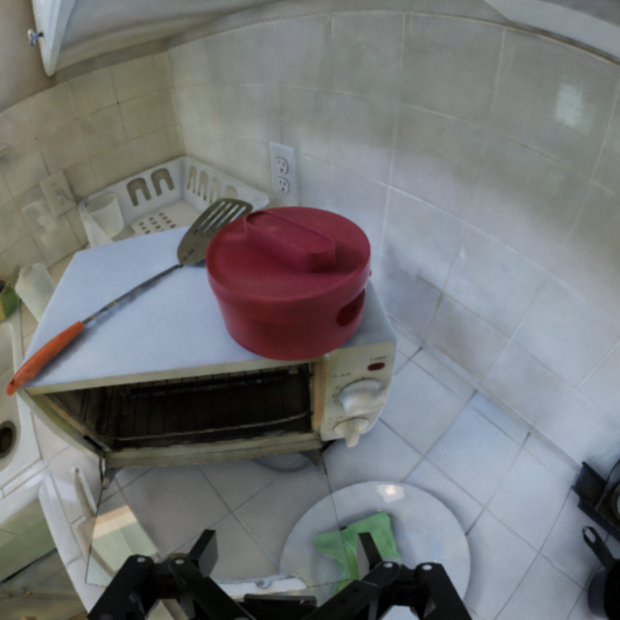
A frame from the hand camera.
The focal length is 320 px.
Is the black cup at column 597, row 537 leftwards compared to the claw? No
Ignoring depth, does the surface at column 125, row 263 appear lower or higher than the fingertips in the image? Higher
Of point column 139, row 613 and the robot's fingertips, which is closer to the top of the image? The robot's fingertips
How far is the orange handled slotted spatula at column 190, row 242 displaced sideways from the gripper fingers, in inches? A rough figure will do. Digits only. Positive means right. -4
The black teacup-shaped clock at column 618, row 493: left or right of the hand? right
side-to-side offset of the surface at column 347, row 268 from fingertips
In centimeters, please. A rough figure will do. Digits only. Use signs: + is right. 4
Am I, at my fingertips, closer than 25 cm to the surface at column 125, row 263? No
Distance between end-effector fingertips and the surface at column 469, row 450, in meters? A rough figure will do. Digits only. 0.31
